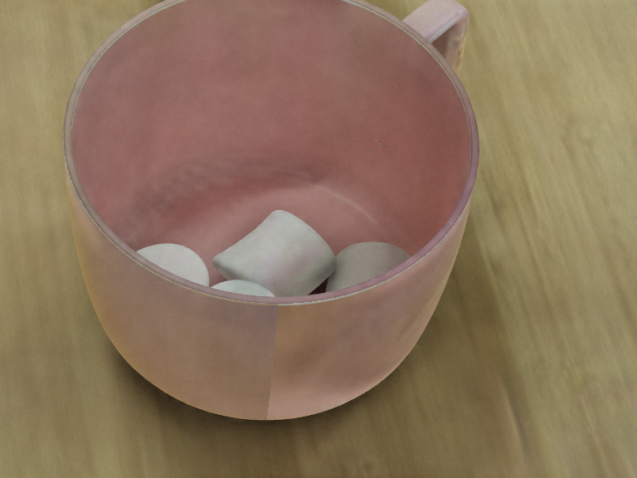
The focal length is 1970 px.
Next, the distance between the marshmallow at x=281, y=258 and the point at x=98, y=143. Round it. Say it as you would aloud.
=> Three inches
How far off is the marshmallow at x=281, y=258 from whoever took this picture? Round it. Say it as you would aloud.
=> Twenty-five inches
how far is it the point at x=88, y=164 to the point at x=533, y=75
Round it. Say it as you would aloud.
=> Seven inches
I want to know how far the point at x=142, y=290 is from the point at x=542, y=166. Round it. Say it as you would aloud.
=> Eight inches
